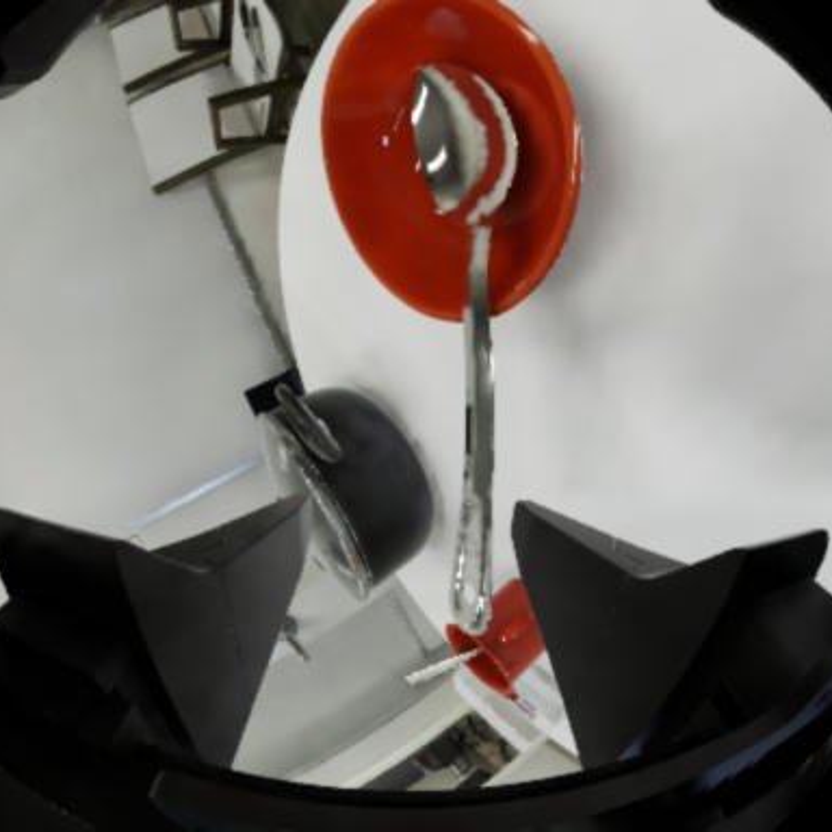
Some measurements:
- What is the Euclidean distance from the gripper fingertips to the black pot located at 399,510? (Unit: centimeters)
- roughly 27.4 centimeters
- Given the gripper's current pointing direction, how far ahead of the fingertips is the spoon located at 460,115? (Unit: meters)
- roughly 0.101 meters
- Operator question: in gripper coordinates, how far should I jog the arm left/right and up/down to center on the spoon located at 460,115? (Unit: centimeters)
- right 3.0 centimeters; up 16.6 centimeters
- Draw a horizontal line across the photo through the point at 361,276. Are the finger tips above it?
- no
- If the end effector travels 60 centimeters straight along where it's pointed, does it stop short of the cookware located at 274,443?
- no
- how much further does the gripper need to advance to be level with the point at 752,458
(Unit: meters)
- roughly 0.025 meters
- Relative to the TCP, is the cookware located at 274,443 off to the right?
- no
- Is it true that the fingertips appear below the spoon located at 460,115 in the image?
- yes
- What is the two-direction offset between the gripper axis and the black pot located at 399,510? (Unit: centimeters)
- right 0.3 centimeters; down 12.4 centimeters
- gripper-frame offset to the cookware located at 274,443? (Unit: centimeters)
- left 12.2 centimeters; down 6.6 centimeters; forward 26.7 centimeters
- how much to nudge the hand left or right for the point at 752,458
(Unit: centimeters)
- right 16.1 centimeters
